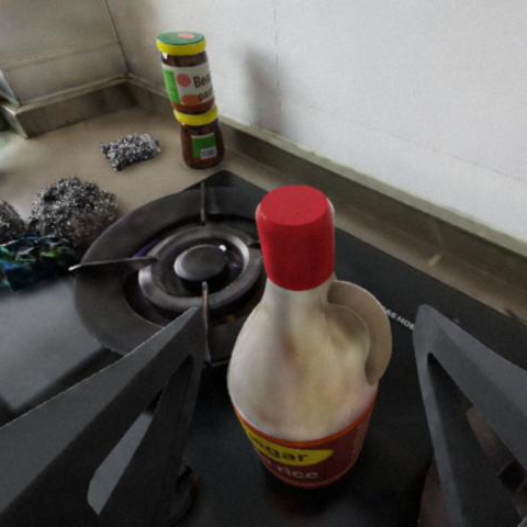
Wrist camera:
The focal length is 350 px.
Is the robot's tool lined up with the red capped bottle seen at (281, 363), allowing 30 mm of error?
Nope

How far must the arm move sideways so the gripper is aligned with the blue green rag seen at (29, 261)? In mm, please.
313 to the left

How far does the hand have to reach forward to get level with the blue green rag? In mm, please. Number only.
238

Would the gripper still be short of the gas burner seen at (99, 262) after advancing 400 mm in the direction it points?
Nope

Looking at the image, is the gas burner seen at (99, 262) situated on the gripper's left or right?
left

